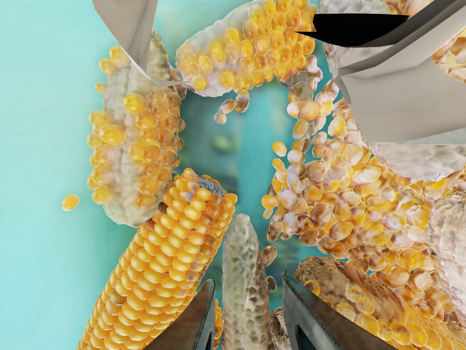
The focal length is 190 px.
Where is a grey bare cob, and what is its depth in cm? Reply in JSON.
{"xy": [241, 315], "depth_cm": 9.4}
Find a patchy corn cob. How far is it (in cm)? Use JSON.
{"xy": [123, 165], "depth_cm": 7.4}
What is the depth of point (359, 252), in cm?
9.6
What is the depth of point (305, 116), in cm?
9.7
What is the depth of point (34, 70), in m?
0.066
